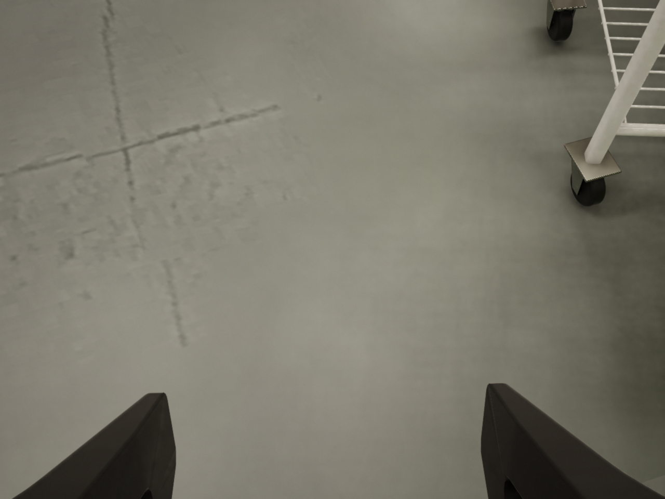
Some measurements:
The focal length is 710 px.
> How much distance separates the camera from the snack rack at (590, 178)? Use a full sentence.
The snack rack at (590, 178) has a depth from the camera of 735 mm.
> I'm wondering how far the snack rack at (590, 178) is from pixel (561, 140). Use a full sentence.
The vector from pixel (561, 140) to the snack rack at (590, 178) has a length of 112 mm.
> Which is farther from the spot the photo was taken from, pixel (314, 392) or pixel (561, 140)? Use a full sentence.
Out of pixel (314, 392) and pixel (561, 140), the one further from the camera is pixel (561, 140).
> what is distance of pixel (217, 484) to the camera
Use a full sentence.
The depth of pixel (217, 484) is 643 mm.
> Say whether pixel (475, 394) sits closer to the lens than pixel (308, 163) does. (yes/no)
Yes.
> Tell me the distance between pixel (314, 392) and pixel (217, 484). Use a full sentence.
The Euclidean distance from pixel (314, 392) to pixel (217, 484) measures 122 mm.
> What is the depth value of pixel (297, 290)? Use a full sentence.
From the viewpoint of this photo, pixel (297, 290) is 738 mm away.
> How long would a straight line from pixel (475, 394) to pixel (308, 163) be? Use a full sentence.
The segment joining pixel (475, 394) and pixel (308, 163) has a length of 321 mm.
